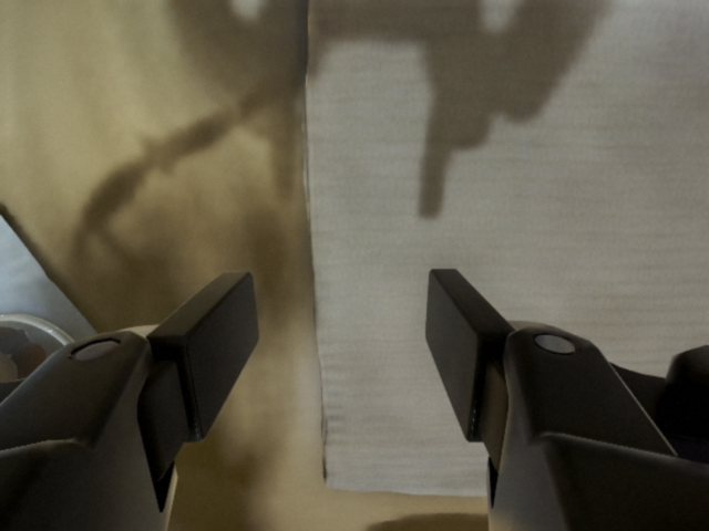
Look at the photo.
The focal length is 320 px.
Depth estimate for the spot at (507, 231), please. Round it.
0.12 meters.
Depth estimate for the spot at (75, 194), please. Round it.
0.13 meters.
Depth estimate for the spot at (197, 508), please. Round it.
0.17 meters.
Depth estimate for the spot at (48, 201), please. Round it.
0.13 meters.
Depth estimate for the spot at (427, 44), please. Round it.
0.10 meters.
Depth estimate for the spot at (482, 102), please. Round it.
0.11 meters.
